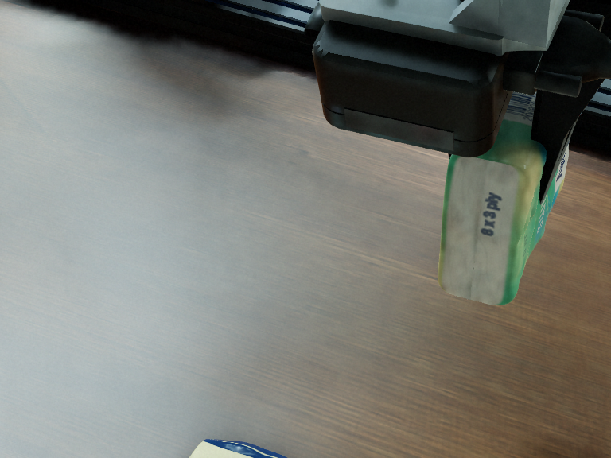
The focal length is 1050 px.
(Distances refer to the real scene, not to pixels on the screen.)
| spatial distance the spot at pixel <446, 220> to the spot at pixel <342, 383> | 9.3 cm |
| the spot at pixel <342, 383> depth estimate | 38.0 cm |
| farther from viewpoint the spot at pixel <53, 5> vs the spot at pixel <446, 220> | The spot at pixel <53, 5> |
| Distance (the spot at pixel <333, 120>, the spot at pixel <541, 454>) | 17.6 cm |
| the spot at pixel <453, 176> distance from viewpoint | 30.6 cm |
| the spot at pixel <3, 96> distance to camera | 51.6 cm |
